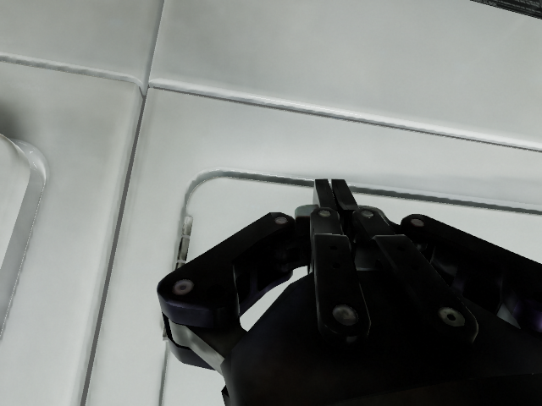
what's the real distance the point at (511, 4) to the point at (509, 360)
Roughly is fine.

19 in

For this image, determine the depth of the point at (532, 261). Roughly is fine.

4 in

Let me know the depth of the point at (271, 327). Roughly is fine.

3 in

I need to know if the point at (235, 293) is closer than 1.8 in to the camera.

No

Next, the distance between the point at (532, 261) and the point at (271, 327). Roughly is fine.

3 in

